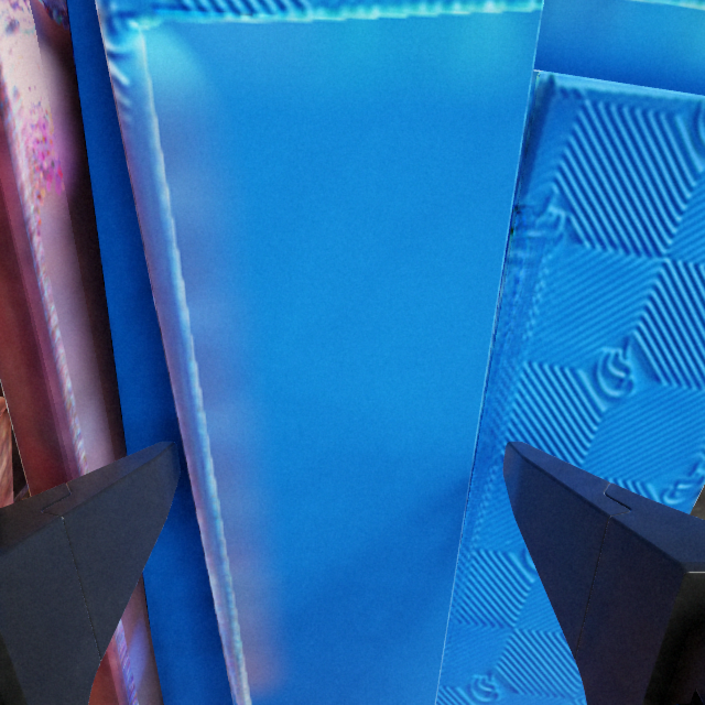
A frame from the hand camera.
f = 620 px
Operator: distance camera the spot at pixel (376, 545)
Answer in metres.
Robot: 0.168 meters
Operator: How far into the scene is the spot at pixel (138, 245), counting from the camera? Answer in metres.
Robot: 0.154 meters
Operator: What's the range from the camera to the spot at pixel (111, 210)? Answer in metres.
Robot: 0.150 meters
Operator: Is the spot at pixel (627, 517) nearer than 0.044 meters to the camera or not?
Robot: nope
